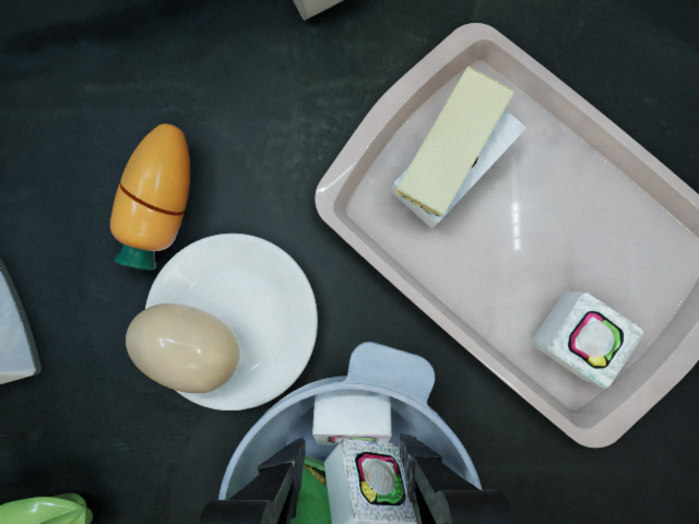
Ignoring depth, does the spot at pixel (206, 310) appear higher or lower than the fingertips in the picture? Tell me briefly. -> The spot at pixel (206, 310) is higher in the picture.
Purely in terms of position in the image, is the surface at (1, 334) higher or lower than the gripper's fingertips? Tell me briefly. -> The surface at (1, 334) is higher in the image.
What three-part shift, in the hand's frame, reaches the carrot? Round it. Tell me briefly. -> Estimate: 10 cm left, 13 cm up and 2 cm forward.
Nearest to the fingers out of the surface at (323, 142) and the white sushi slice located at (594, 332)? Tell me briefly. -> The nearer one: the white sushi slice located at (594, 332).
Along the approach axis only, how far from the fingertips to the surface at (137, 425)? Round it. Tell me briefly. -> 3 cm ahead.
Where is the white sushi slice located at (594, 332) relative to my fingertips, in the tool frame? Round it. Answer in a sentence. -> In the tool frame, the offset from the fingertips to the white sushi slice located at (594, 332) is 13 cm right, 6 cm up and 1 cm forward.
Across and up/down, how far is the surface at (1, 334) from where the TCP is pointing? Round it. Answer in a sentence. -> Go 20 cm left and 5 cm up.
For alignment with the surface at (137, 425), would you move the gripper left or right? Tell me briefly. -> Easy: left.
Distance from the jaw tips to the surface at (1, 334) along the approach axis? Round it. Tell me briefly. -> Approx. 3 cm.
